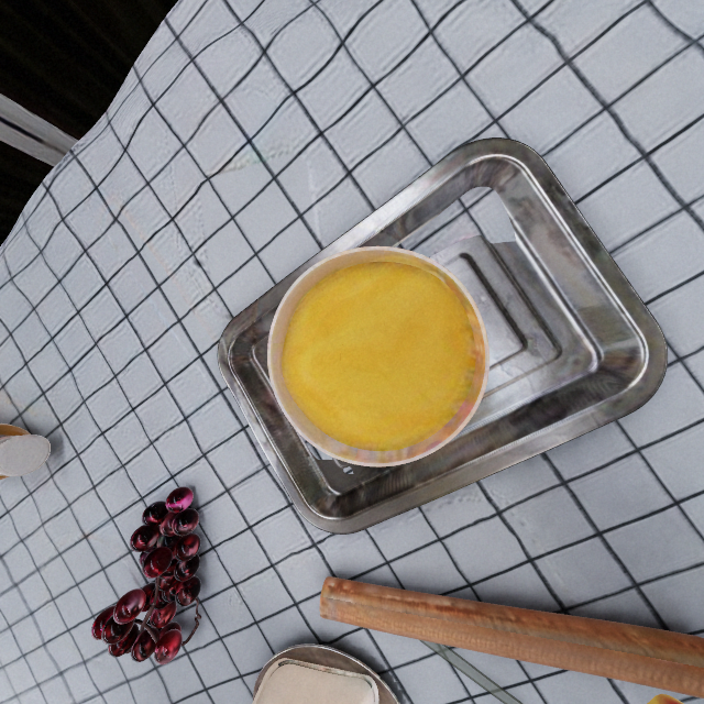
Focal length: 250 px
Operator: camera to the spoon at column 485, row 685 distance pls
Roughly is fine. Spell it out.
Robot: eighteen centimetres
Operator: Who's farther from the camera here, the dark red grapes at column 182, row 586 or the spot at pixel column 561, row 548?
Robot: the dark red grapes at column 182, row 586
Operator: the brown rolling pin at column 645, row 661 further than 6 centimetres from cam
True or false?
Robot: true
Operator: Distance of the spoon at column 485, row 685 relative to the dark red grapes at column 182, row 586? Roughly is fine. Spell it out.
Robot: twenty-five centimetres
